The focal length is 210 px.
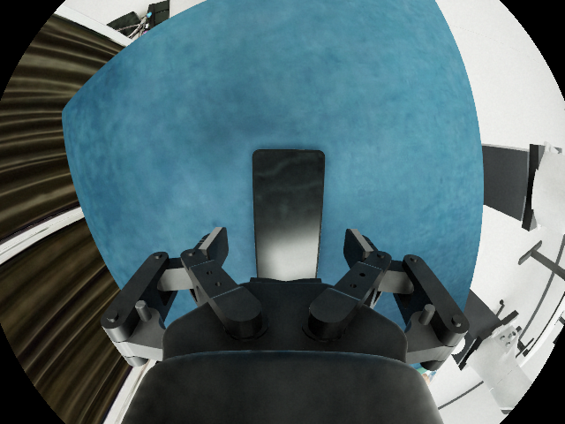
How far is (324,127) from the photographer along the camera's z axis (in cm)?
19.5

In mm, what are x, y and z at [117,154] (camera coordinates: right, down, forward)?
(-211, -74, 203)

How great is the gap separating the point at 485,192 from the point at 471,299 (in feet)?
1.335

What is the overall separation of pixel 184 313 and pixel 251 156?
25.6 centimetres

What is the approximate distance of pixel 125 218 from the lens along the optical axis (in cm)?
23.0

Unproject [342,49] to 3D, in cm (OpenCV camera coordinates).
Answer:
(6.3, -17.0, 16.7)

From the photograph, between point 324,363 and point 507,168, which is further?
point 507,168

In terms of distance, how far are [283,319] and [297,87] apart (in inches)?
7.85

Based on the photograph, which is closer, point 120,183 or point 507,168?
point 120,183

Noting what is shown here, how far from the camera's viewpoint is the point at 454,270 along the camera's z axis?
0.808ft

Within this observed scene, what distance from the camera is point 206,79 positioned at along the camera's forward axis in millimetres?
180

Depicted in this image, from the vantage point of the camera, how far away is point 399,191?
21.2 centimetres

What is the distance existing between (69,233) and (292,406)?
760 millimetres

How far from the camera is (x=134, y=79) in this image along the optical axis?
174 mm

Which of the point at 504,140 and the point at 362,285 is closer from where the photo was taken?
the point at 362,285

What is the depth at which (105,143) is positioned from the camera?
7.80 inches

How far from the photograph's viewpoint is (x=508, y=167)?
23.8 cm
